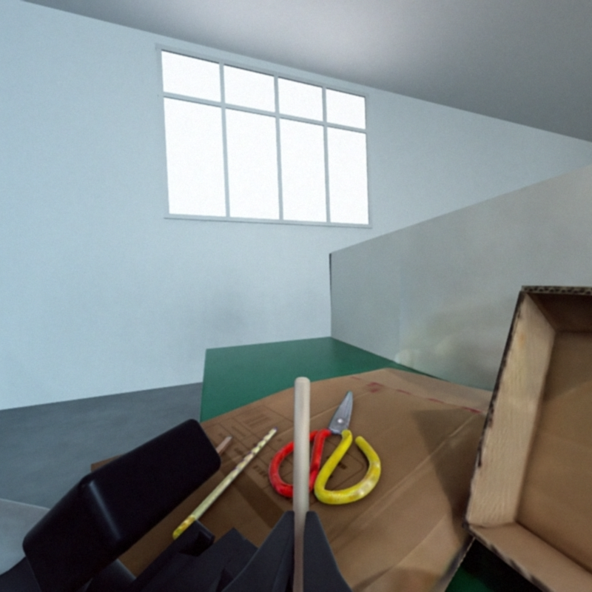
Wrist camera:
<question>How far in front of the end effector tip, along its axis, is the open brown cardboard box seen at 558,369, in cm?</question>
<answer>Roughly 20.0 centimetres ahead of the tips.</answer>
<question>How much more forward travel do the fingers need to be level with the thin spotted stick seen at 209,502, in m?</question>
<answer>I'd say 0.169 metres.</answer>
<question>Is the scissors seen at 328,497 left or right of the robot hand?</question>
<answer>It's right for the scissors seen at 328,497.</answer>
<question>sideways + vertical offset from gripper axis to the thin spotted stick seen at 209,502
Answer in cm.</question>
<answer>Shift 9.7 centimetres left and 12.5 centimetres down.</answer>
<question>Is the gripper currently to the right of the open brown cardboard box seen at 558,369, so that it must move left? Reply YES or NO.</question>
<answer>NO</answer>
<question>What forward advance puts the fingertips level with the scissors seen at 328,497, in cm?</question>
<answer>Close to 16.3 centimetres.</answer>
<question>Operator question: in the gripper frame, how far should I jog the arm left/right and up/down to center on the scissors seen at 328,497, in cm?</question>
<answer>Shift 1.3 centimetres right and 11.6 centimetres down.</answer>
